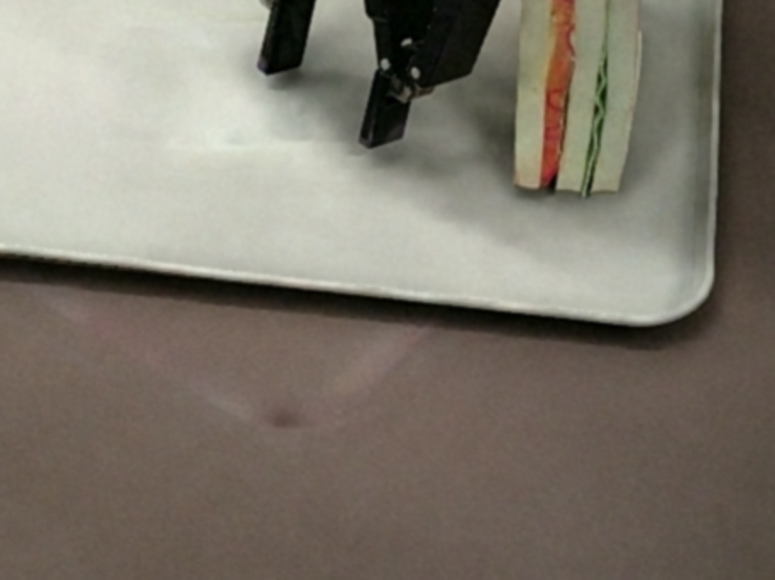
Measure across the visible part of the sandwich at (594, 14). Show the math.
Physical size ≈ 5.0 cm
Edges: (521, 8), (639, 18)
Apparent size = √((639 - 521)² + (18 - 8)²) = 118 px
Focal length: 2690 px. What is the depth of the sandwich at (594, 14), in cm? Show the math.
Depth = focal length × physical size / apparent size = 2690 × 5.0 / 118 = 114.0 cm
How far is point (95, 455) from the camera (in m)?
1.041
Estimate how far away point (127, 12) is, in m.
1.247
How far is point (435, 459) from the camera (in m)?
1.038
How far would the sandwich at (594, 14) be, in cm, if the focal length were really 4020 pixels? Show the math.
Depth = focal length × physical size / apparent size = 4020 × 5.0 / 118 = 170.3 cm
